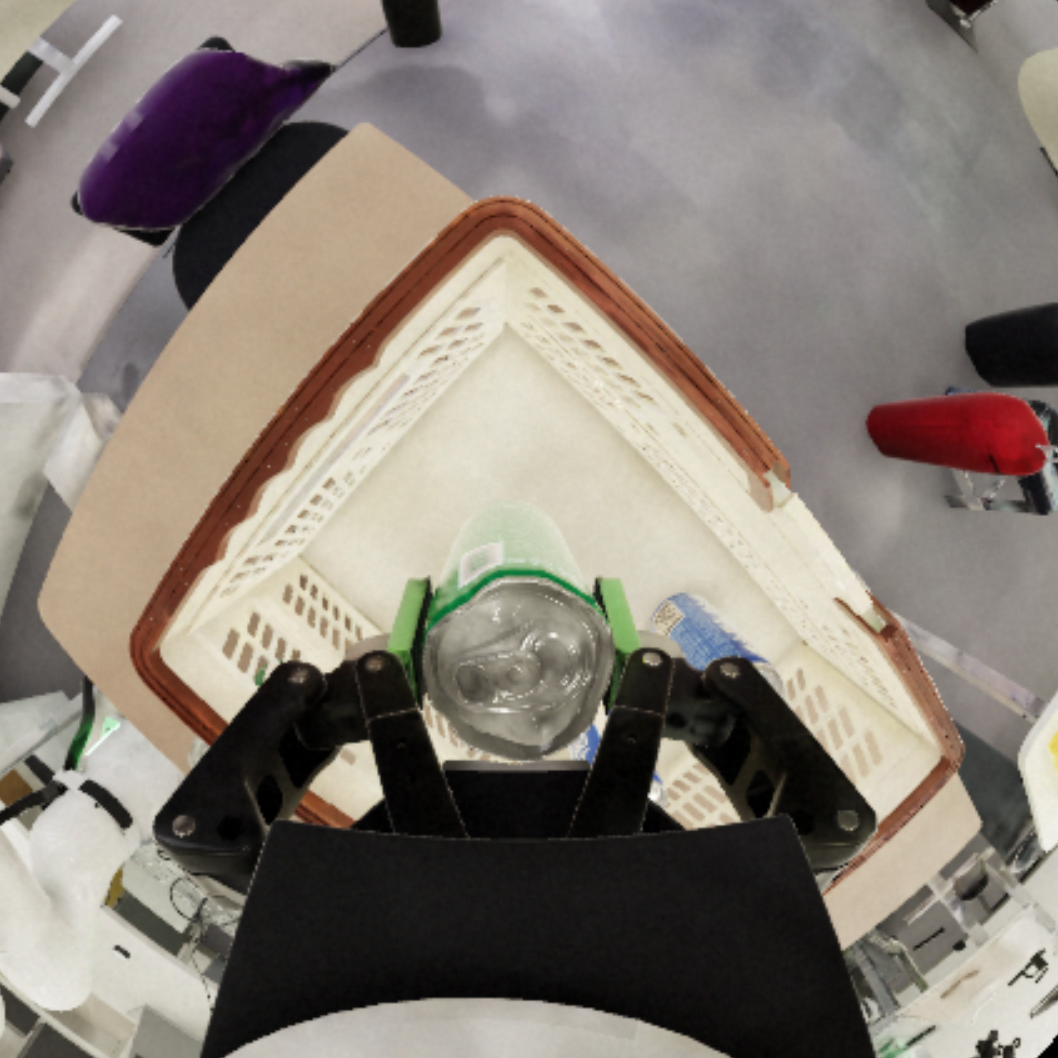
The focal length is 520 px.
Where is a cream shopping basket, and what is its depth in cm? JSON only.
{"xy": [451, 433], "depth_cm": 36.7}
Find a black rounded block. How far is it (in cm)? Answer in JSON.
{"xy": [996, 353], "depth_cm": 102.7}
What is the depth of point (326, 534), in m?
0.381
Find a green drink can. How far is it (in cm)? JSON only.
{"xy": [523, 586], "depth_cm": 12.7}
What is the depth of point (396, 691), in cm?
11.0
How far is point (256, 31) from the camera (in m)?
0.997
